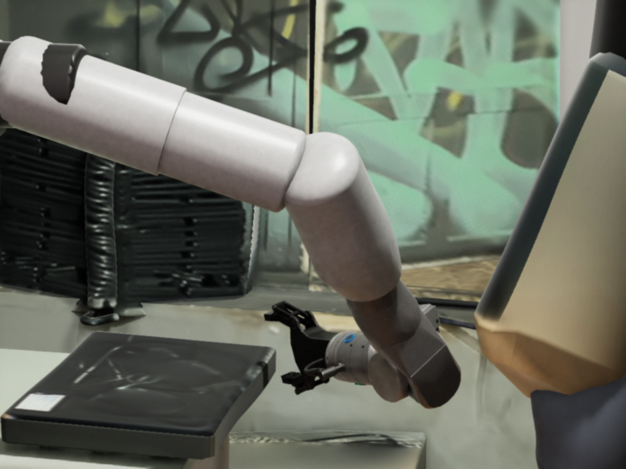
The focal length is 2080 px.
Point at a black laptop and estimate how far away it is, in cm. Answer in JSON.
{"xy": [165, 419], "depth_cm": 231.2}
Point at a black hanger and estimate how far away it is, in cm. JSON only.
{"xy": [423, 300], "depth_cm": 334.7}
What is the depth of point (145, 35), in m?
3.35
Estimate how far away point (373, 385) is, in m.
2.27
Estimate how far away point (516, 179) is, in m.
3.56
